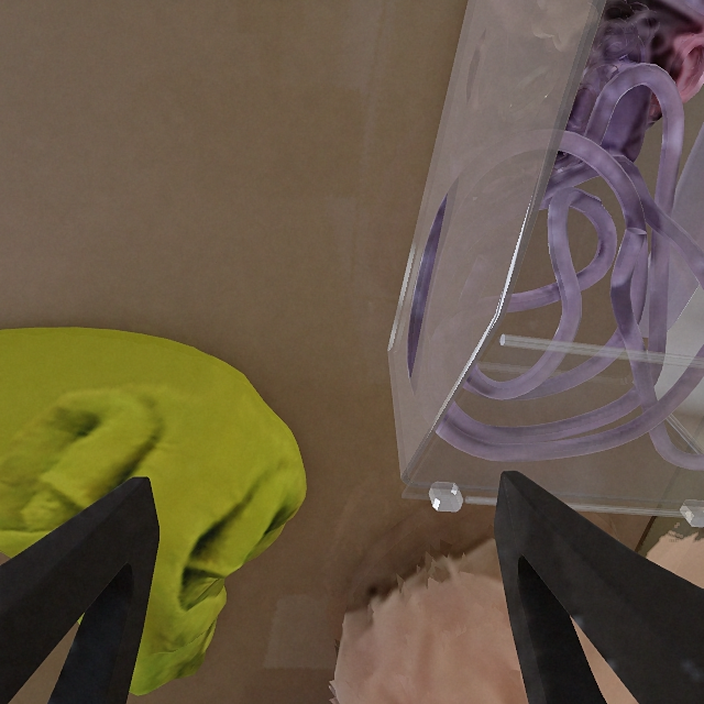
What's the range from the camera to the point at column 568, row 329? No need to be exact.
0.19 m
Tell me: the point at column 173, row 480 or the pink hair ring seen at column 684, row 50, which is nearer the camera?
the pink hair ring seen at column 684, row 50
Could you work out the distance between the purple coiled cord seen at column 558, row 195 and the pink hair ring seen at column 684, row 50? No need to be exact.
0.06 m
